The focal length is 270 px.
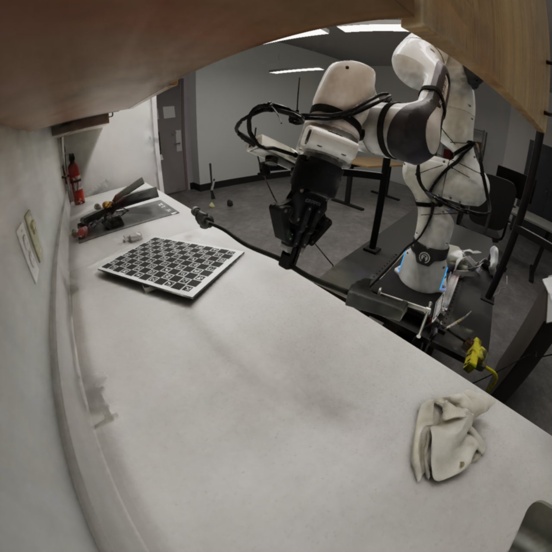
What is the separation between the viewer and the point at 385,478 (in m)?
0.30

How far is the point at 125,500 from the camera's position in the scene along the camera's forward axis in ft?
0.83

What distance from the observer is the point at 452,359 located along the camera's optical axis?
1.53 metres

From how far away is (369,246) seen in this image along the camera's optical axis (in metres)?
1.05

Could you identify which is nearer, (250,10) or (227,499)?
(250,10)

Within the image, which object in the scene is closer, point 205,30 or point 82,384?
point 205,30

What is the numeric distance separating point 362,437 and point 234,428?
0.20 meters

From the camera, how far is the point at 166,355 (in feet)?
1.66

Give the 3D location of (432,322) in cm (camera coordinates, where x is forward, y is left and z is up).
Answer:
(61.2, -40.0, -11.9)

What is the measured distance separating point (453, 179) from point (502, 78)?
1.478ft

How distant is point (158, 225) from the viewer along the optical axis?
109.2 cm

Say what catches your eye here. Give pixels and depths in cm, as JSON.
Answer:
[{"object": "checkerboard calibration board", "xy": [183, 272], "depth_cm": 73.5}, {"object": "black gooseneck clamp", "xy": [357, 293], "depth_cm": 35.8}, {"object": "crumpled white cloth", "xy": [451, 440], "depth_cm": 30.8}, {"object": "black angular contraption", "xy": [115, 204], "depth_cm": 104.5}, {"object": "fire extinguisher", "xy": [75, 170], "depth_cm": 136.5}]

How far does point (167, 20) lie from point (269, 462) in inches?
19.88

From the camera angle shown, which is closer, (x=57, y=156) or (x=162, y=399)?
(x=162, y=399)

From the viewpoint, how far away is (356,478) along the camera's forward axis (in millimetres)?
307

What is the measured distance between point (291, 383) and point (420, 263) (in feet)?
1.69

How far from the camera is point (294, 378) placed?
473 mm

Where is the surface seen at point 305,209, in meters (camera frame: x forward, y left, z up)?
(0.392, -0.043, 0.098)
